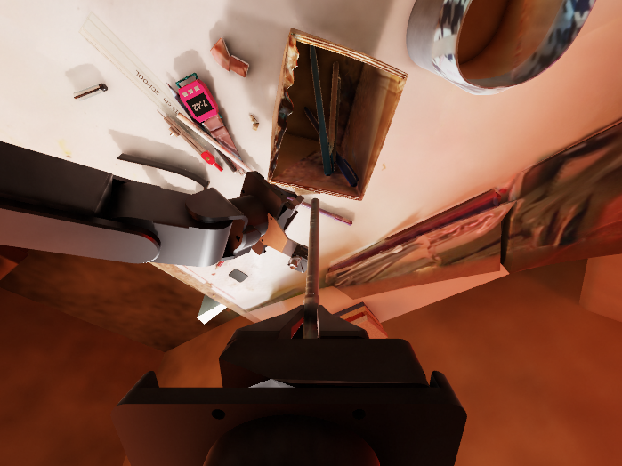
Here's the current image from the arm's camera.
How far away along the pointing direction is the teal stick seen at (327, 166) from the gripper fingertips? 17.8 centimetres
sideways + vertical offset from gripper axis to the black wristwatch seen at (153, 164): Left: 25.9 centimetres, then up: 10.1 centimetres
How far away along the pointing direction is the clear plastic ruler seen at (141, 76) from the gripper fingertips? 24.3 centimetres
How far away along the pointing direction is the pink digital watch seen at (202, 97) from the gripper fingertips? 24.5 centimetres
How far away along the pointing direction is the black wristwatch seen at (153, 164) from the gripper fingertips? 27.3 centimetres
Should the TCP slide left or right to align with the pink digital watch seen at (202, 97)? Left
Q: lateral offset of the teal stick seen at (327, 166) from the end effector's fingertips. Right: 1.2 centimetres
